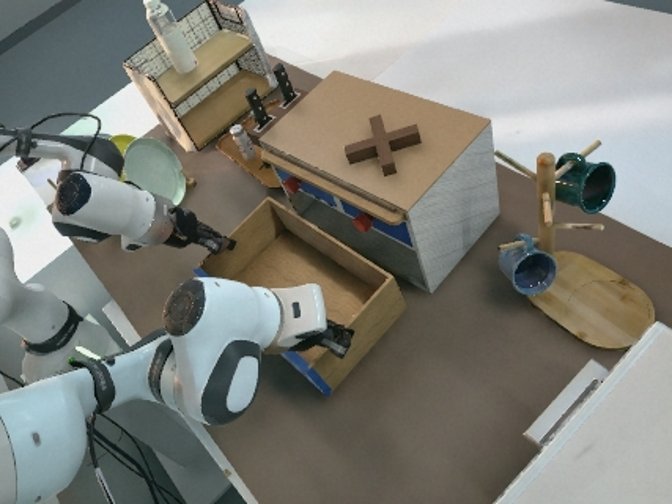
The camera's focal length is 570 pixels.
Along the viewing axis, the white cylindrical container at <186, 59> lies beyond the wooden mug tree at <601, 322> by 530 millimeters.
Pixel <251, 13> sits 1957 millimeters from the camera.
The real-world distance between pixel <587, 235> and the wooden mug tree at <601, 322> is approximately 186 millimeters.
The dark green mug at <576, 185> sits 830 millimeters from the camera.
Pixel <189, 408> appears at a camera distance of 674 millimeters.
